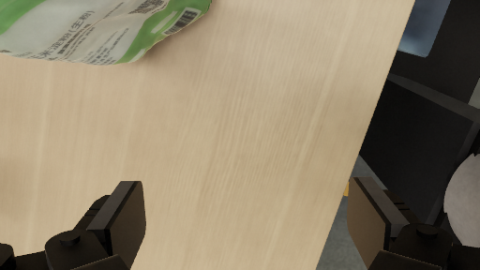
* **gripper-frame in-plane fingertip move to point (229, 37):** Left: 0.013m / up: 0.042m
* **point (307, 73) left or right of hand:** Right
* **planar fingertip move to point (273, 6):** Right: 0.031m / up: 0.073m
